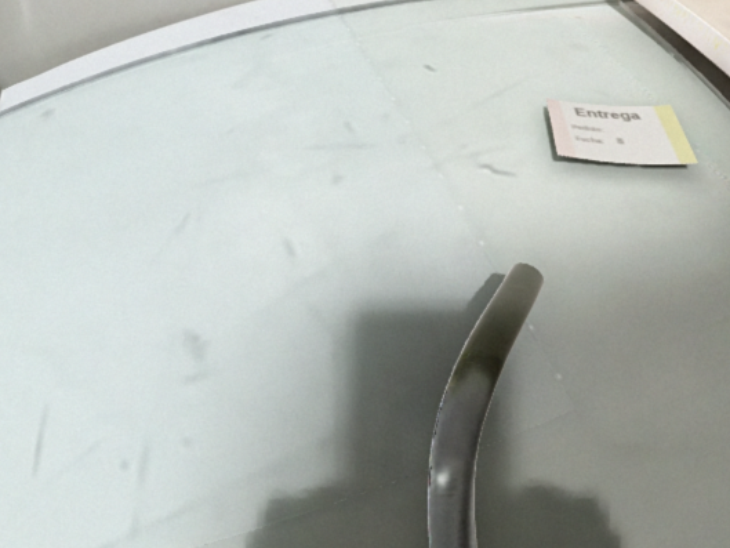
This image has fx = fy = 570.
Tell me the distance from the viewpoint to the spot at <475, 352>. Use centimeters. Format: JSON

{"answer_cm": 10.2}

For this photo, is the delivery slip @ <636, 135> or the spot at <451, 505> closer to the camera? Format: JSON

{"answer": "spot at <451, 505>"}

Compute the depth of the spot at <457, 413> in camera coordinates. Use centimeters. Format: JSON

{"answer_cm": 9.5}

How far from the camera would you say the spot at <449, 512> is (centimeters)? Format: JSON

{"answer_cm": 8.8}

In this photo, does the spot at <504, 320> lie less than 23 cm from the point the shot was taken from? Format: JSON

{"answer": true}

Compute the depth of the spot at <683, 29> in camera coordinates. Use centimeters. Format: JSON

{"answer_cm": 23.4}

